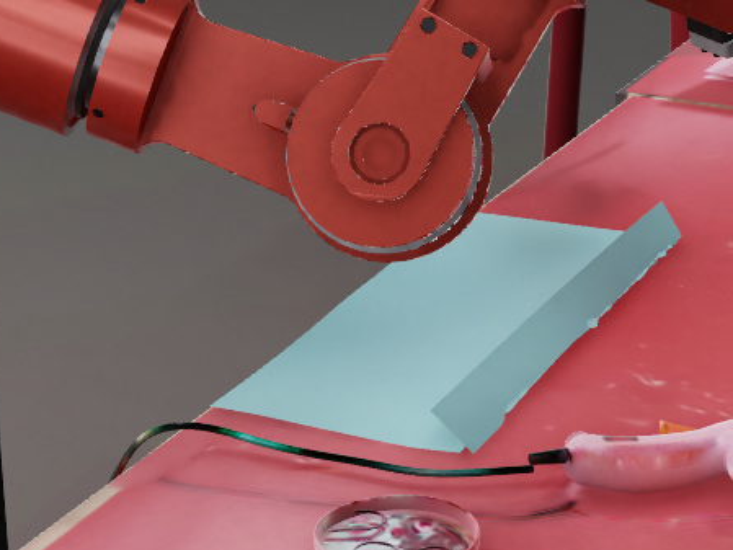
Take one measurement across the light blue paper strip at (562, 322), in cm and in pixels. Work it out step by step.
Physical size ≈ 2.5 cm
Opposite edges: (543, 303), (577, 337)
Size in pixels = sqrt((577 - 543)^2 + (337 - 303)^2) = 48 px
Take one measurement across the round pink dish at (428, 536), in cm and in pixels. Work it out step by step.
Physical size ≈ 7.6 cm
Opposite edges: (313, 542), (479, 542)
Size in pixels = 479 - 313 = 166 px
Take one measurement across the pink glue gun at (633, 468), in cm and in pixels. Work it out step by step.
Physical size ≈ 2.7 cm
Opposite edges: (629, 435), (636, 494)
Size in pixels = sqrt((636 - 629)^2 + (494 - 435)^2) = 59 px
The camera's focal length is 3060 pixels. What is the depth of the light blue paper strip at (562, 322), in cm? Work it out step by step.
Depth = focal length * physical size / size in pixels = 3060 * 2.5 / 48 = 159.4 cm
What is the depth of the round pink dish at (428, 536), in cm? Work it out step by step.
Depth = focal length * physical size / size in pixels = 3060 * 7.6 / 166 = 140.1 cm
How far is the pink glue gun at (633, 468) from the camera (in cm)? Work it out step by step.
Depth = focal length * physical size / size in pixels = 3060 * 2.7 / 59 = 140.0 cm
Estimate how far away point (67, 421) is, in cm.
332.3
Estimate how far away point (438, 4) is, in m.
1.115
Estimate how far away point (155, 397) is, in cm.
337.2
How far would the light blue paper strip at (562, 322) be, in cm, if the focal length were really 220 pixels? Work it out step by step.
Depth = focal length * physical size / size in pixels = 220 * 2.5 / 48 = 11.5 cm
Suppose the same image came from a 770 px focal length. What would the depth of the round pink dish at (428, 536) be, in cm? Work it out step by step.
Depth = focal length * physical size / size in pixels = 770 * 7.6 / 166 = 35.3 cm
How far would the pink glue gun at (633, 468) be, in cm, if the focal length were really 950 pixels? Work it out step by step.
Depth = focal length * physical size / size in pixels = 950 * 2.7 / 59 = 43.5 cm
